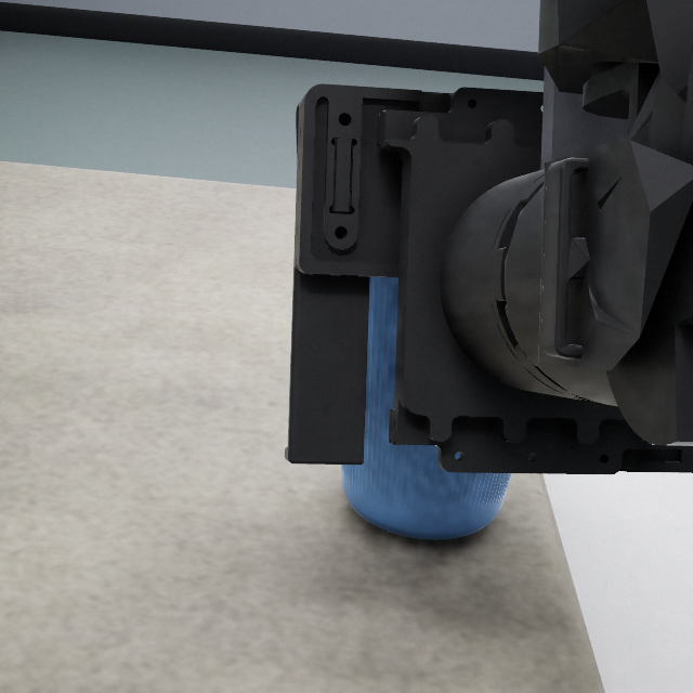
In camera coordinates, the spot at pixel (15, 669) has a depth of 0.41m.
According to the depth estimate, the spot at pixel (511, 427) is 0.38m from the camera.
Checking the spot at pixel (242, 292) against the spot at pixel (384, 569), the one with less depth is the spot at pixel (384, 569).
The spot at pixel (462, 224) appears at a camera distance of 0.37m.
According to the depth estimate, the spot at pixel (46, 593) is 0.44m from the camera.
